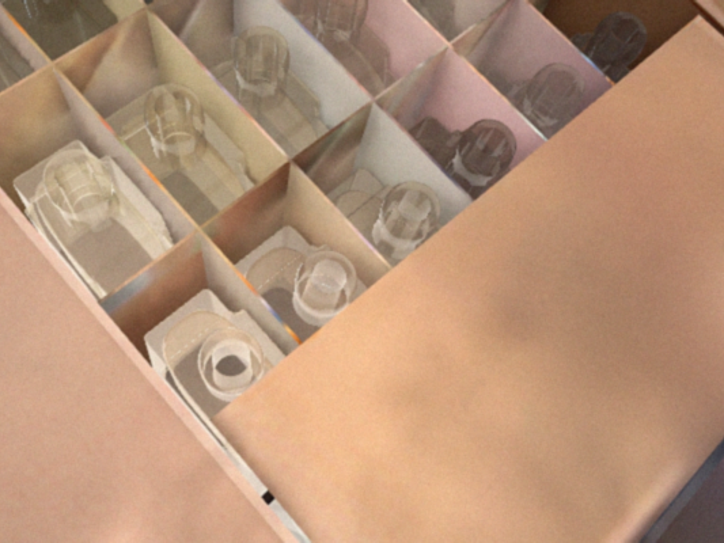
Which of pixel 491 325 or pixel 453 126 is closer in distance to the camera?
pixel 491 325

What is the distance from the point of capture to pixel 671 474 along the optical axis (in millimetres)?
286

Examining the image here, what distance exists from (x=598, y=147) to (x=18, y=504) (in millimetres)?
283

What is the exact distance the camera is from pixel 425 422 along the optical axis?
0.921 ft

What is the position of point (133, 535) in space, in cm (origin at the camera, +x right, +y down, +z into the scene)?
(-7.3, 8.5, 21.8)

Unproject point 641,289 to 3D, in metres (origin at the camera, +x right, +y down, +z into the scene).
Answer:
(0.126, 0.008, 0.312)

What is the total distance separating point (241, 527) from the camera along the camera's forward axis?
0.802ft

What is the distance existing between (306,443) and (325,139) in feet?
0.478

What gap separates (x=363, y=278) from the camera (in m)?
0.350

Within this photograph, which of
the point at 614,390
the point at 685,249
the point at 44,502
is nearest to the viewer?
the point at 44,502

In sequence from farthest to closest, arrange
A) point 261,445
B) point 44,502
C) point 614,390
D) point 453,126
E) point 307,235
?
point 453,126
point 307,235
point 614,390
point 261,445
point 44,502

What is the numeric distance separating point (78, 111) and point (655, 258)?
28.9 centimetres

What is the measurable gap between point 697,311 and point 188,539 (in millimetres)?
236

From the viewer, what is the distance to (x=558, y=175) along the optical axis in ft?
1.067

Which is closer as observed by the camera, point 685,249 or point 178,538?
point 178,538

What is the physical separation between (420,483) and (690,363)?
0.434ft

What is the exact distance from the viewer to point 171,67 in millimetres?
366

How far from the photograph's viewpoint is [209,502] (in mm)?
243

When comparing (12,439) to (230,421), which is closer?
(12,439)

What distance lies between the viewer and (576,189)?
0.324 meters

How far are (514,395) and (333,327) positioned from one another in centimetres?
8.1

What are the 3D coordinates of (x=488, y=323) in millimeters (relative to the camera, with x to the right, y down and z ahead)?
(55, 23, 298)

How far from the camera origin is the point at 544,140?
0.351m
